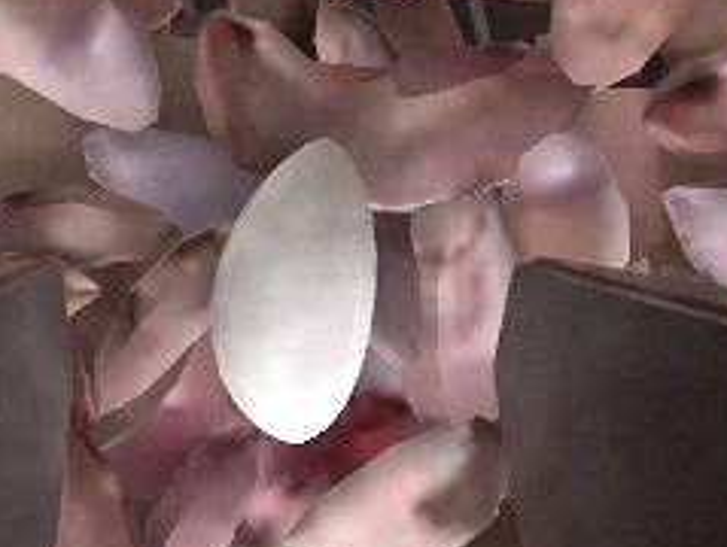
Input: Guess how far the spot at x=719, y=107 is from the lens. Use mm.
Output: 116
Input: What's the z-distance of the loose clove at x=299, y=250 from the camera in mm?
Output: 102
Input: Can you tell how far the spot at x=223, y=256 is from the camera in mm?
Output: 104
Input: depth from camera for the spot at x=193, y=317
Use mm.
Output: 110
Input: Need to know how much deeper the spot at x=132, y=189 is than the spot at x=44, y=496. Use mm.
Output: 26
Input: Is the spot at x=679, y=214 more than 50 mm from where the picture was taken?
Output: Yes
